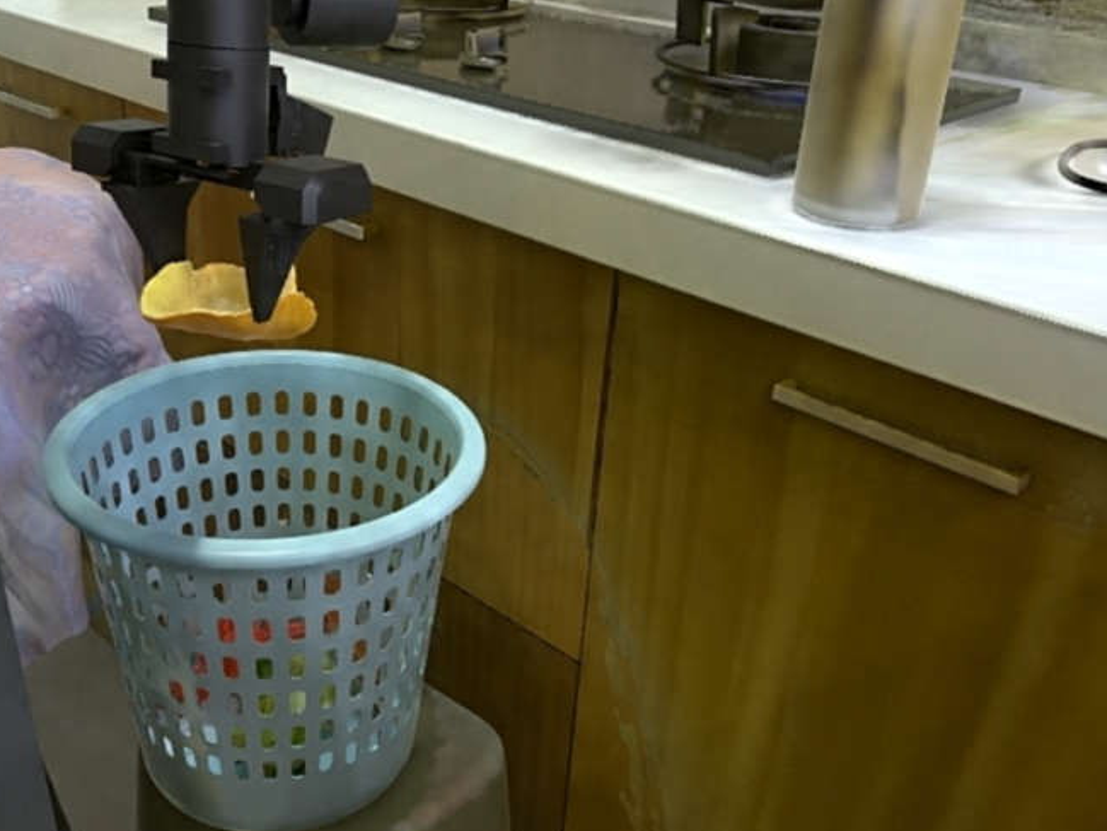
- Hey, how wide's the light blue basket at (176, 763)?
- Roughly 22.9 centimeters.
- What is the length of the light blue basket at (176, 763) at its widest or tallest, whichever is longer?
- Roughly 33.8 centimeters.
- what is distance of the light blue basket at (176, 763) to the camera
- Roughly 78.1 centimeters.
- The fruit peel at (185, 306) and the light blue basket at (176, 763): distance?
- Roughly 30.6 centimeters.
